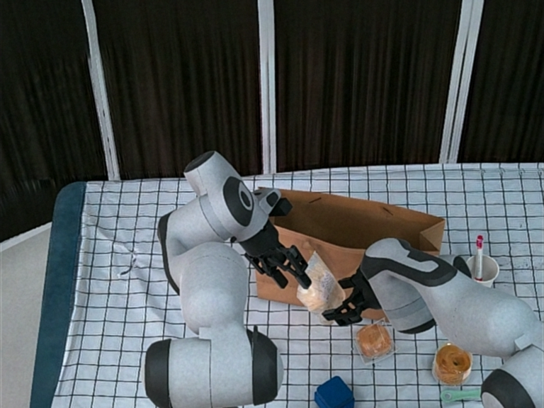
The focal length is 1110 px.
extra camera distance pixel (320, 97) compared to pixel (418, 381) - 0.5 meters
extra camera distance the round food container at pixel (447, 367) compared to pixel (271, 366) - 0.7 meters
extra camera distance pixel (57, 81) compared to pixel (423, 386) - 0.4 meters
camera range to pixel (98, 305) - 2.6 meters
distance from camera to the green brush at pixel (457, 393) - 2.4 meters
the bread bun at pixel (382, 343) depth (from camera) - 2.5 meters
depth to pixel (104, 348) - 2.5 meters
